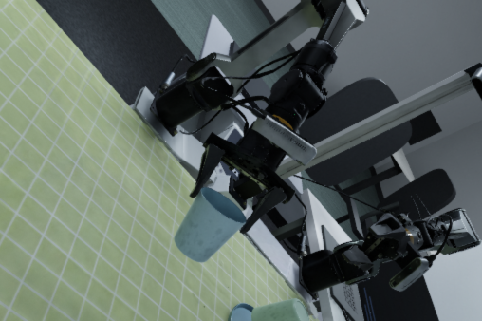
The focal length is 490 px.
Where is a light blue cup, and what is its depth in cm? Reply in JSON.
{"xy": [213, 220], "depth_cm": 63.3}
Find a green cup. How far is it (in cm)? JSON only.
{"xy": [286, 317], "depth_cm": 85.2}
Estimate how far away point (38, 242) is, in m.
0.642
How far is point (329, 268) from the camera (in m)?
1.216
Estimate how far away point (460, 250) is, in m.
1.201
